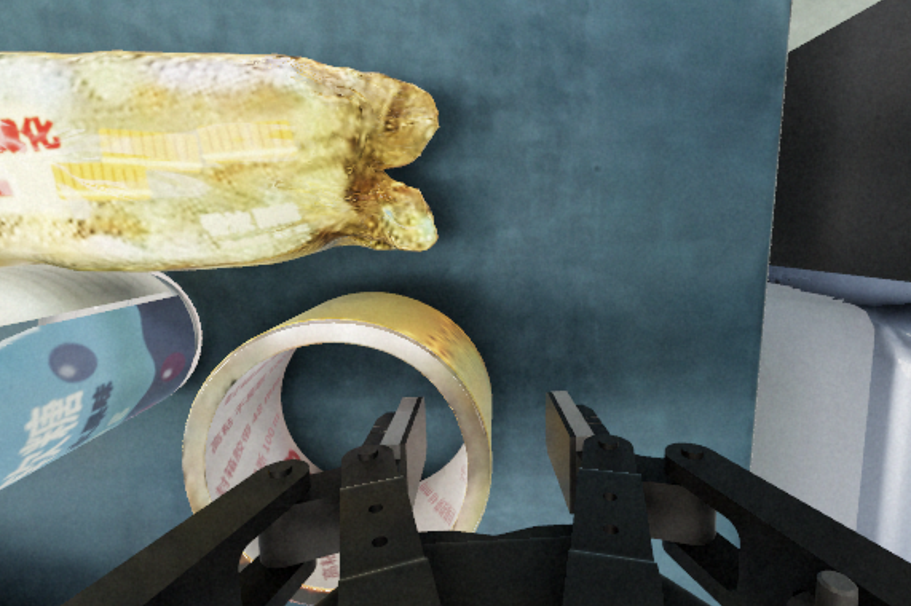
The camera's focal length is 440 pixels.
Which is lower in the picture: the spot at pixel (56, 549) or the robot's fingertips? The spot at pixel (56, 549) is lower in the picture.
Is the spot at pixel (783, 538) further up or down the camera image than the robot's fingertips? The spot at pixel (783, 538) is further down in the camera image.
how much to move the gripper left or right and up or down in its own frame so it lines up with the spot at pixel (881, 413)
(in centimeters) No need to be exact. It's 23 centimeters to the right and 4 centimeters down in the gripper's frame.
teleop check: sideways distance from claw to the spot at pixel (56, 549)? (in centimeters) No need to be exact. 18 centimeters to the left, more or less.
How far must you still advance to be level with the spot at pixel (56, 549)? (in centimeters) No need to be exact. About 3 centimeters, forward only.
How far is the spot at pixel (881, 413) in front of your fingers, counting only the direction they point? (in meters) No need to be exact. 0.09 meters or so.
